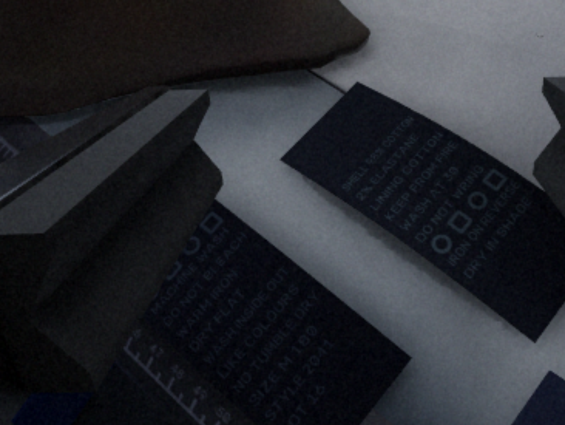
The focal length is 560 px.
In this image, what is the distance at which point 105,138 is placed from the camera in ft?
0.275

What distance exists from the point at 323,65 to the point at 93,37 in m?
0.085

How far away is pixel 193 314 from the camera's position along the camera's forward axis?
0.164m

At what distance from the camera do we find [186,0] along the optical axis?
0.211 m

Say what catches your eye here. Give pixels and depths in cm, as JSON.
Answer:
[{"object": "dark rectangular label", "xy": [232, 280], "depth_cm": 16.5}]

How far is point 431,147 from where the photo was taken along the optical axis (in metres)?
0.174

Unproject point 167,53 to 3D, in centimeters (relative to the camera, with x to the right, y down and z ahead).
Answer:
(-3.9, -5.5, 20.9)

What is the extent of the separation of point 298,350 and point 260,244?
0.033 metres

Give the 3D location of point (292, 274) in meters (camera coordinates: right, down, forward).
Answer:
(0.004, 0.018, 0.160)

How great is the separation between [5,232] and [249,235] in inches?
4.47

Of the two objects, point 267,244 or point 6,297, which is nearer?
point 6,297

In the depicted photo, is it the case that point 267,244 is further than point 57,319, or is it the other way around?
point 267,244

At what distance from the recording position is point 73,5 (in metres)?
0.226

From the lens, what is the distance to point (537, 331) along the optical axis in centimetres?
14.6

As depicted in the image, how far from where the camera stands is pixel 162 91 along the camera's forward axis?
108mm

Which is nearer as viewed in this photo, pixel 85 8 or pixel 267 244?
pixel 267 244

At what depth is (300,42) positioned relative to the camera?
0.201m

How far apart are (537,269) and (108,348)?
0.416 ft
